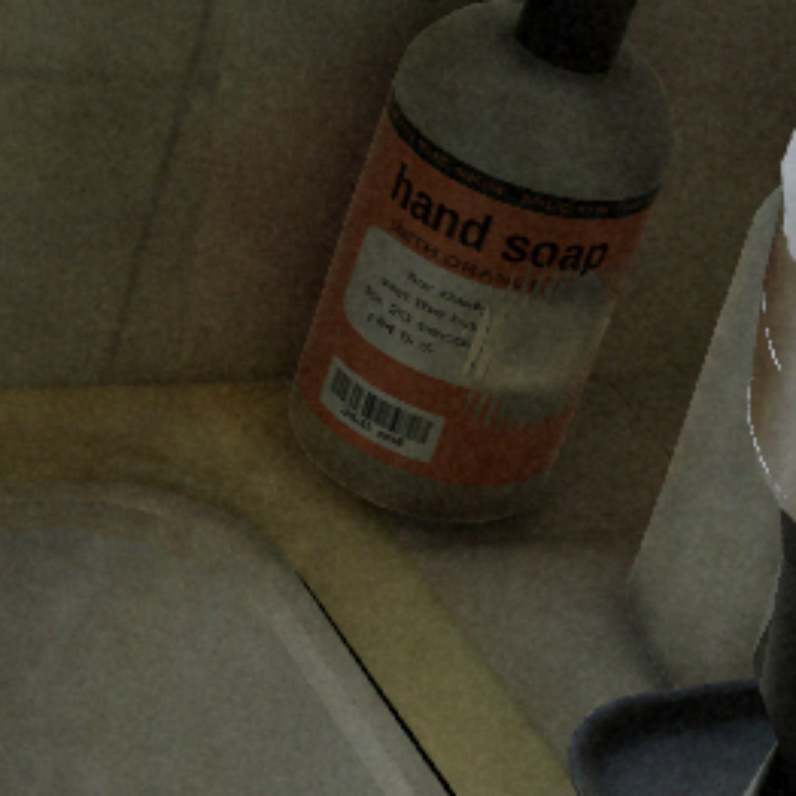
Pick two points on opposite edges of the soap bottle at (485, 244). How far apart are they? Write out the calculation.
Actual span ≈ 12.6 cm
Opposite edges: (388, 507), (552, 66)
Apparent span = √((552 − 388)² + (507 − 66)²) = 471 px
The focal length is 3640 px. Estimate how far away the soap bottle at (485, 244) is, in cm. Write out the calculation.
Depth = focal length × actual span ÷ apparent span = 3640 × 12.6 ÷ 471 = 97.4 cm
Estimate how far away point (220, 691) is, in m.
0.963
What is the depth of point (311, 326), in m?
0.965
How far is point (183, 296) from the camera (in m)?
0.962
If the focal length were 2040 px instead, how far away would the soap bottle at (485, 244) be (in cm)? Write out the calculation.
Depth = focal length × actual span ÷ apparent span = 2040 × 12.6 ÷ 471 = 54.6 cm
